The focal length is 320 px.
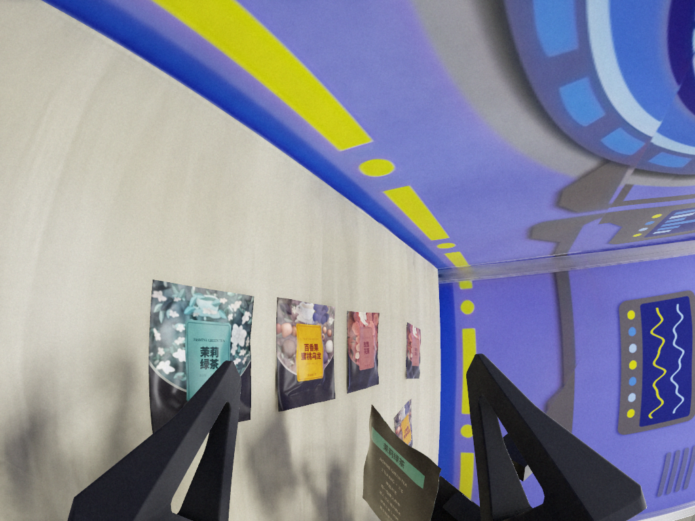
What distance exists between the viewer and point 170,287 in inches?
6.54

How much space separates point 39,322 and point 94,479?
0.275 ft

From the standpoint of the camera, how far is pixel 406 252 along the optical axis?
550 mm

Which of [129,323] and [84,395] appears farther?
[129,323]

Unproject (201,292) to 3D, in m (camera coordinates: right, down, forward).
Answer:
(-0.091, 0.020, 0.185)

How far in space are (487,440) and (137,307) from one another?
0.175m

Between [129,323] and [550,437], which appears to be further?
[129,323]

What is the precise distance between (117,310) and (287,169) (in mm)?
192

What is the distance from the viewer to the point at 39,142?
0.319ft

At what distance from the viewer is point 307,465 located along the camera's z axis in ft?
0.816

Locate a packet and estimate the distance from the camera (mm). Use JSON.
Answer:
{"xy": [386, 471], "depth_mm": 173}

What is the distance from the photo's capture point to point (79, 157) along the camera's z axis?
119 mm

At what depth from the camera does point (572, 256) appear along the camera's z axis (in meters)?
0.618

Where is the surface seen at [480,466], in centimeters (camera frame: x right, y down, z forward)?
(4.8, 7.4, 9.1)

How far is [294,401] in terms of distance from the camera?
246 millimetres

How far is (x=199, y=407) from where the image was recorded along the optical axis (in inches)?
3.18

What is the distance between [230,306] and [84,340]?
0.329 ft

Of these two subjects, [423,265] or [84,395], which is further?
[423,265]
